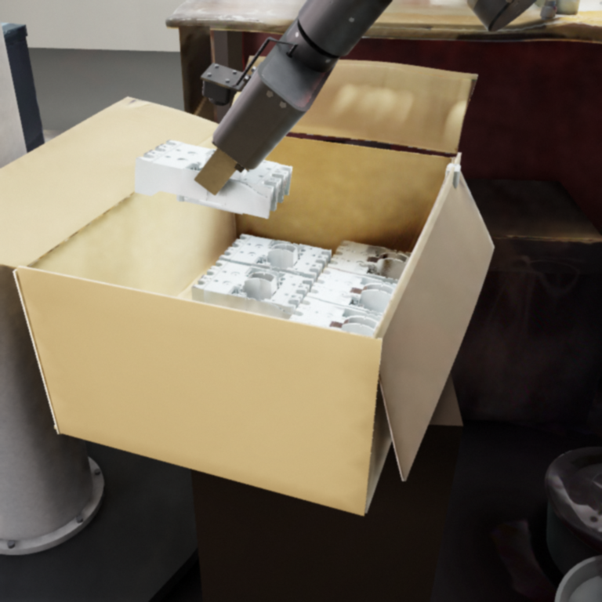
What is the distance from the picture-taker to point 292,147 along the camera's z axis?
865 mm

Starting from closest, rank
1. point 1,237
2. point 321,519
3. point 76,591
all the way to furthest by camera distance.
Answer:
point 1,237
point 321,519
point 76,591

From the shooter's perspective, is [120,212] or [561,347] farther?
[561,347]

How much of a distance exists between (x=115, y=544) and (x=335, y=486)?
60.1cm

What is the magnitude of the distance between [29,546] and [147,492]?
19.2 cm

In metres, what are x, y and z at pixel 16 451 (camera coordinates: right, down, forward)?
(-0.391, 0.207, 0.930)

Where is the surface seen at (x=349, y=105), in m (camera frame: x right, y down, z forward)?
(0.061, -0.246, 0.853)

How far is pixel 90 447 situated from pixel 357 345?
2.830 feet

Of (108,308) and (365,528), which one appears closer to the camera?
(108,308)

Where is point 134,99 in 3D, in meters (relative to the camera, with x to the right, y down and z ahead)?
(-0.237, -0.286, 0.965)

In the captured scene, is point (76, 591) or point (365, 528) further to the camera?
point (76, 591)

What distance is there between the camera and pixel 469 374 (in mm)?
1281

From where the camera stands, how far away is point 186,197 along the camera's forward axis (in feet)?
2.057

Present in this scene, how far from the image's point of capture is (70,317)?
1.837ft

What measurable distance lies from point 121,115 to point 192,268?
0.231 m

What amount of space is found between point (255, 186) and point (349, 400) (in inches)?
8.45

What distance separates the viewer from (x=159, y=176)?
0.621 meters

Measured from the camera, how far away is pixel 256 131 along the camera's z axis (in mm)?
500

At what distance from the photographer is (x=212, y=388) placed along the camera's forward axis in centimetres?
54.7

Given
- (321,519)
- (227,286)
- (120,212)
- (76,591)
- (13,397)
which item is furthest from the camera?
(76,591)

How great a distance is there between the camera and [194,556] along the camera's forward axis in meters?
1.020

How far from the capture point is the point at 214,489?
0.724m

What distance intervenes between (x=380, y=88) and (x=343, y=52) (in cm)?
36.6
